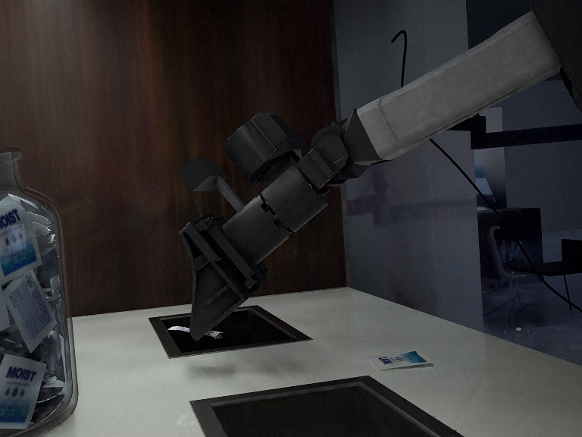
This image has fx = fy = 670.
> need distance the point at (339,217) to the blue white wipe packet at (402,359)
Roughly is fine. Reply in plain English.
I'd say 0.56 m.
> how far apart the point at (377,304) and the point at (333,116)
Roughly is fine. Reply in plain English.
Estimated: 0.38 m.
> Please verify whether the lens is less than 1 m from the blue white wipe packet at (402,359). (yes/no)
yes
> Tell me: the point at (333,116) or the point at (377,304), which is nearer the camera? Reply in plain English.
Closer: the point at (377,304)
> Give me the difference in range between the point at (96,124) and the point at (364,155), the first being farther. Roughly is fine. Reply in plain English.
0.48 m, approximately.
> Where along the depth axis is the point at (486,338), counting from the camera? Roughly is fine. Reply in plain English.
About 0.82 m.
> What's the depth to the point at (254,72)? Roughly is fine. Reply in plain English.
The camera is 1.22 m from the point at (254,72).
